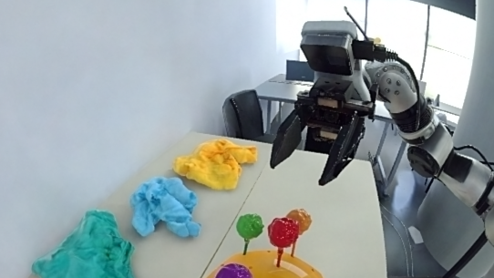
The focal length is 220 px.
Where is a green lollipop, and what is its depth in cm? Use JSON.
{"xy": [245, 226], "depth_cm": 19.6}
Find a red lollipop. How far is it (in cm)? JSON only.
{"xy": [278, 237], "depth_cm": 16.5}
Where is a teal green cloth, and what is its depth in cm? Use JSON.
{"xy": [94, 243], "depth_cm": 38.1}
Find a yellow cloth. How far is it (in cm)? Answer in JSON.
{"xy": [210, 158], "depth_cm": 68.4}
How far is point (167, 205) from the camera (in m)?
0.514
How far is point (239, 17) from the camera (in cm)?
132.2
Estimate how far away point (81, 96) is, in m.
0.463
